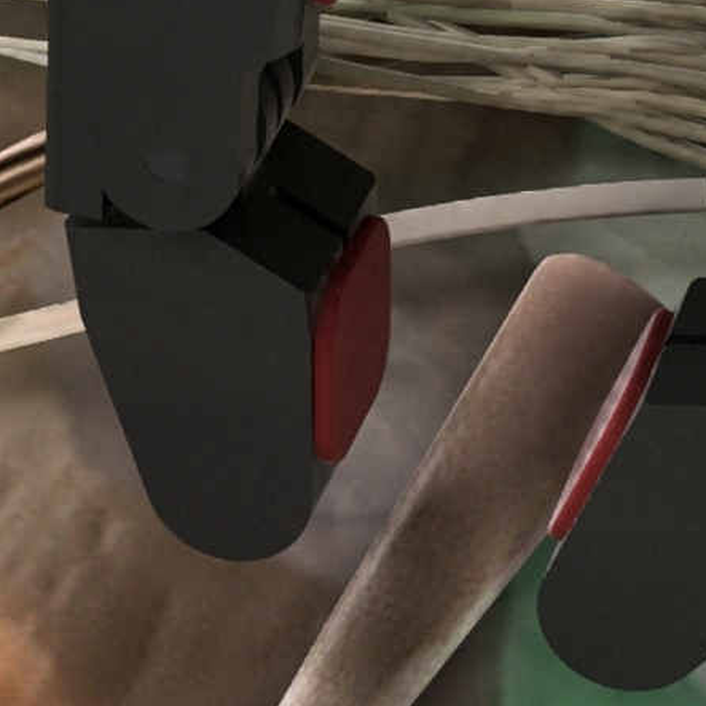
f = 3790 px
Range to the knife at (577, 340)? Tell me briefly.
The camera is 58 cm from the knife at (577, 340).
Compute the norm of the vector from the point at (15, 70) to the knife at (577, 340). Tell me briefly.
Roughly 11 cm in a straight line.
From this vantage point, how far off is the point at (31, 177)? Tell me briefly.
59 cm from the camera.
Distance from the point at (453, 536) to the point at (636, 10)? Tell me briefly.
Around 10 cm.
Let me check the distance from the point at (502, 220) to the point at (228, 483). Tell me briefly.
~8 cm
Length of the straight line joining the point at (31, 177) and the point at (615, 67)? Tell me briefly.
Straight line: 10 cm.
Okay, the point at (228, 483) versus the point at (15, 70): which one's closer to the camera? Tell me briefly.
The point at (228, 483) sits closer.
